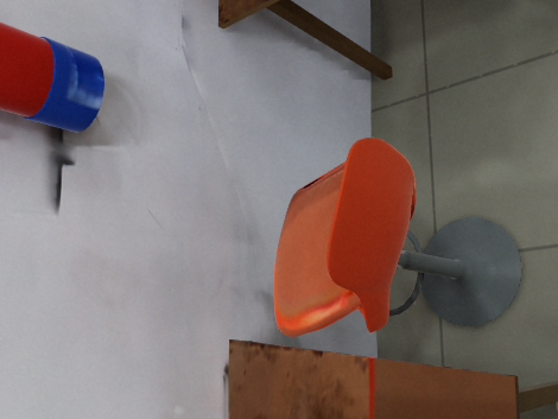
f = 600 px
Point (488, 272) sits 1.83 metres from the camera.
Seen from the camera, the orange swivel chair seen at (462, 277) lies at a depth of 1.84 metres.
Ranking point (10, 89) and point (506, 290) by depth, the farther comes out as point (506, 290).
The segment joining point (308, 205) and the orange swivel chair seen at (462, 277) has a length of 0.69 metres.
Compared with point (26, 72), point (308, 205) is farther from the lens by 0.26 metres.
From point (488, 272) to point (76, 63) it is 1.29 metres.
